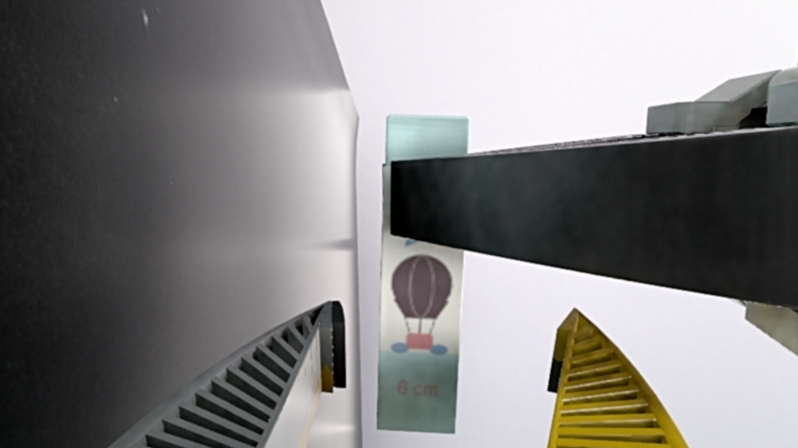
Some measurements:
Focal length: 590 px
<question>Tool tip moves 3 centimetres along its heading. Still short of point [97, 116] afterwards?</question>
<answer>Yes</answer>
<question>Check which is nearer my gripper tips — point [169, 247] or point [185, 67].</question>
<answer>Point [169, 247]</answer>
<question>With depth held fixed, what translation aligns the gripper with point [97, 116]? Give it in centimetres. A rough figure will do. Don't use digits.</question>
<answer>Left nine centimetres, up three centimetres</answer>
